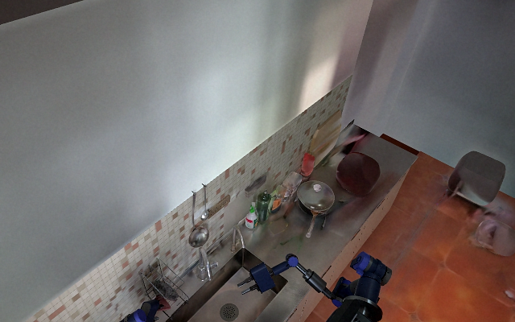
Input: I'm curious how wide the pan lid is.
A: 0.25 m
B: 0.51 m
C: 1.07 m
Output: A
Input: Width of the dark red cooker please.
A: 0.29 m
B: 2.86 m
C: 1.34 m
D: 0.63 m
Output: A
